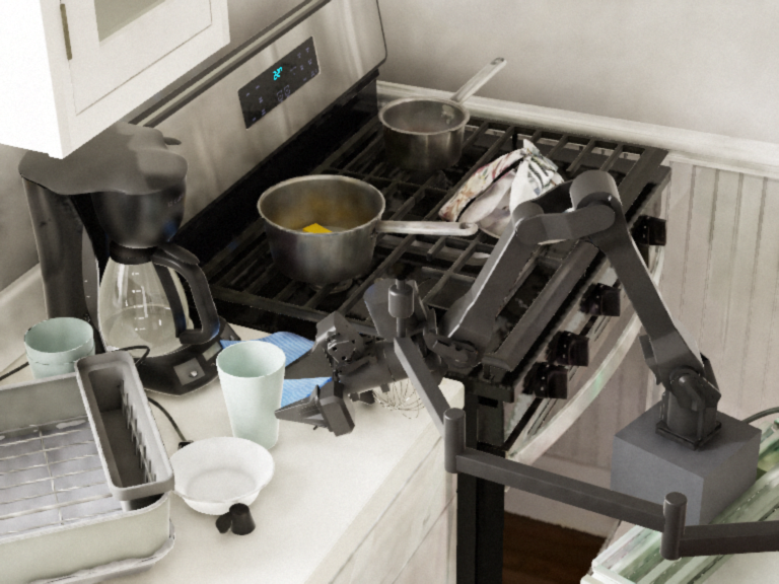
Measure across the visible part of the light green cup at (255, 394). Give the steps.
True size: about 7.6 cm
Edge pixels: (223, 391), (281, 397)
Apparent size = sqrt((281 - 223)^2 + (397 - 391)^2) = 58 px
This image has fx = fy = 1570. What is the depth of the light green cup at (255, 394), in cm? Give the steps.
Depth = focal length * true size / apparent size = 1570 * 7.6 / 58 = 205.7 cm
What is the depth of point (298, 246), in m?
2.319
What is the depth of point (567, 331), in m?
2.427
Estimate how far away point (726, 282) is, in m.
2.921
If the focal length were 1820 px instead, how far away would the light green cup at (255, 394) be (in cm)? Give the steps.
Depth = focal length * true size / apparent size = 1820 * 7.6 / 58 = 238.5 cm
